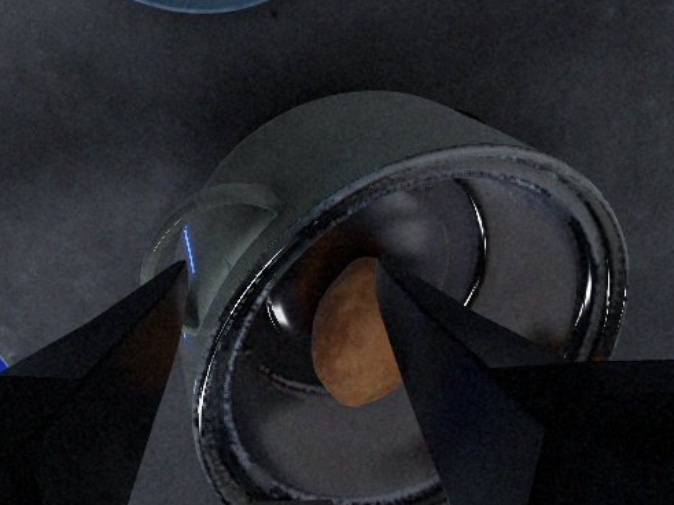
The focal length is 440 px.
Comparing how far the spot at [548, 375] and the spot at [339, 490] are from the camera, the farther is the spot at [339, 490].
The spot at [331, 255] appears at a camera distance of 29.0 cm.
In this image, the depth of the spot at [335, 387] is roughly 28.1 cm.
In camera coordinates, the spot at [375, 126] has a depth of 20.2 cm.
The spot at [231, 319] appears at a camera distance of 17.8 cm.
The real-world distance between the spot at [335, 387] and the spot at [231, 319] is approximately 12.1 cm.
